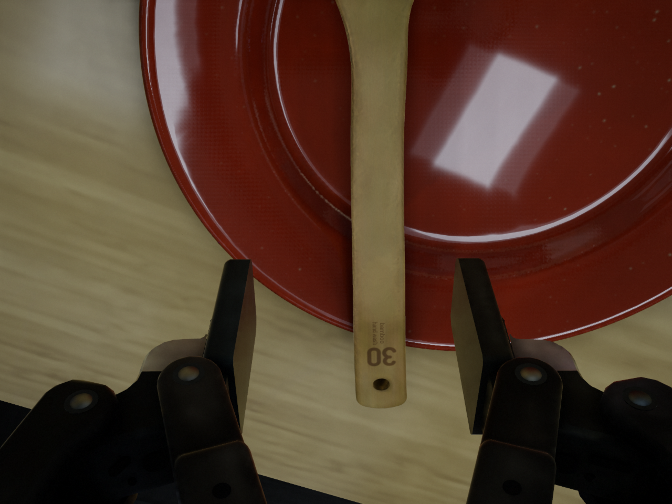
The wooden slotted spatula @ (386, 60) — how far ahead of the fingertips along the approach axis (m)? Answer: 0.094 metres
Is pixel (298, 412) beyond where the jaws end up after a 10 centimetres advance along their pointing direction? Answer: yep
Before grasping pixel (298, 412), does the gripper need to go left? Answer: yep
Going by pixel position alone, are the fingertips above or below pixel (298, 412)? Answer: above
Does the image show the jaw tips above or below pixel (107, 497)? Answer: above
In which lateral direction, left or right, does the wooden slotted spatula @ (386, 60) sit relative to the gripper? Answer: right
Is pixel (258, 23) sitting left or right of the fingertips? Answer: left
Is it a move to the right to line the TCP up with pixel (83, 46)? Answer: nope
